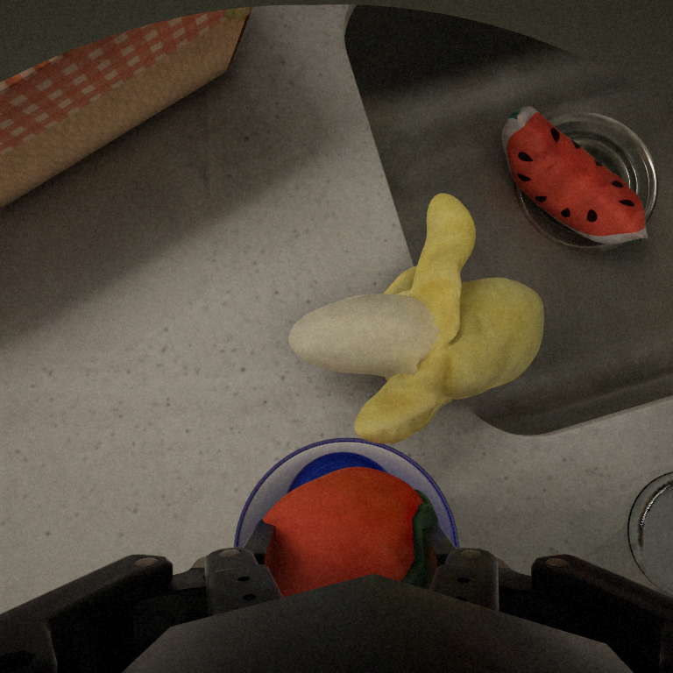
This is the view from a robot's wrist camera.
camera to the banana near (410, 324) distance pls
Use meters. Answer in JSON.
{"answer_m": 0.21}
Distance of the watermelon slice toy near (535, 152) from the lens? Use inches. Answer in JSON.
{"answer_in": 16}
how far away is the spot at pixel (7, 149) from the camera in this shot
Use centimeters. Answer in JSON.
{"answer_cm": 22}
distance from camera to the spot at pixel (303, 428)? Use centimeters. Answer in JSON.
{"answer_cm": 26}
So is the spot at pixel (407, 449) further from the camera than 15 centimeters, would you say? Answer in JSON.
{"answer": true}
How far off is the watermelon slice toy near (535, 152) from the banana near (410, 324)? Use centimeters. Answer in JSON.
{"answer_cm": 26}
